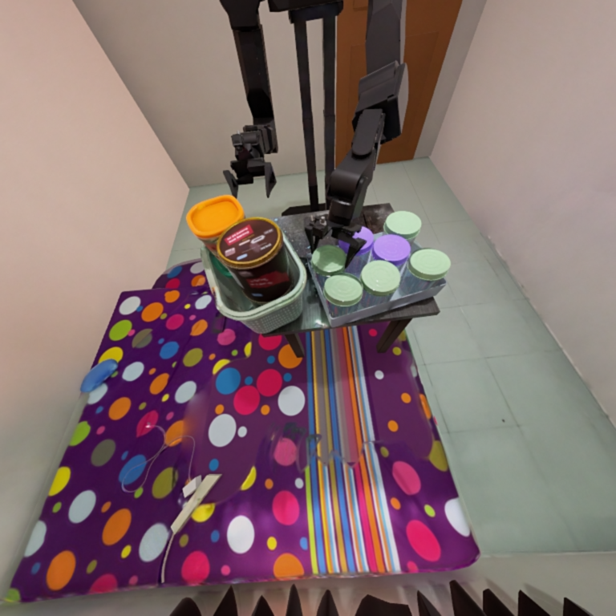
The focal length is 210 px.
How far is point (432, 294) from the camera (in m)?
0.583
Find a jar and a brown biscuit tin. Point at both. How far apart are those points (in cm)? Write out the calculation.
Jar: pixel (406, 280), depth: about 56.1 cm
Brown biscuit tin: pixel (265, 286), depth: about 43.2 cm
Difference in the image plane: about 35.7 cm
Depth difference = 56.1 - 43.2 = 12.9 cm
Total distance = sqrt(difference in the image plane^2 + depth difference^2) = sqrt(35.7^2 + 12.9^2) = 38.0 cm
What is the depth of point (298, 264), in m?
0.491
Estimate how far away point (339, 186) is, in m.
0.431
